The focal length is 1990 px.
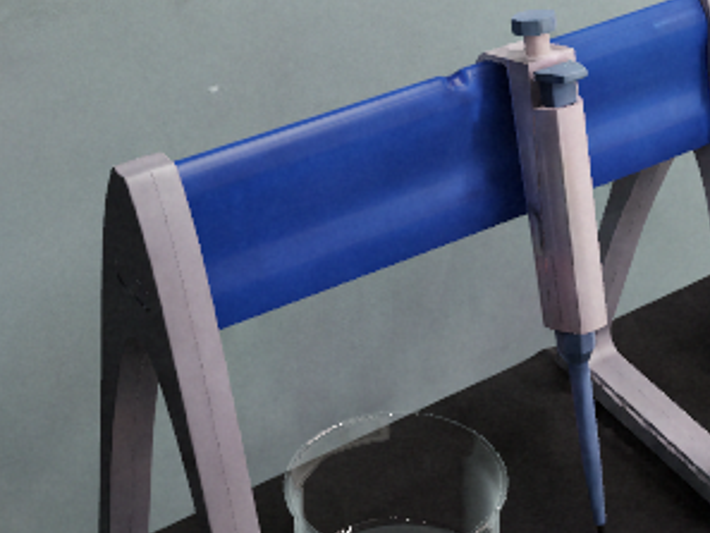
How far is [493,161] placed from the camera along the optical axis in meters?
0.837

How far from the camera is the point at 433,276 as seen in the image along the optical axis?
4.822 ft

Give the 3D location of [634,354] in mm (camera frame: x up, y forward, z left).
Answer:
(-49, 1103, -156)

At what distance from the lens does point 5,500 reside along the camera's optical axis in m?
1.328

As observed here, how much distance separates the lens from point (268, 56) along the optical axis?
4.182 ft

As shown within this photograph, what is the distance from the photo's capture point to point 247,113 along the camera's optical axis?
50.69 inches

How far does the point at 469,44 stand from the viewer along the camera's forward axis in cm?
137.5

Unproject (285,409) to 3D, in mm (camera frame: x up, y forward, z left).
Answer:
(-104, 1445, 50)

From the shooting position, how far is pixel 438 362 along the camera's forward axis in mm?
1521

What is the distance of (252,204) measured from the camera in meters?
0.782

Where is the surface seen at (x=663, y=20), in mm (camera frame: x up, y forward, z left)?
(107, 862, -134)

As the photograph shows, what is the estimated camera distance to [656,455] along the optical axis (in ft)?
3.384
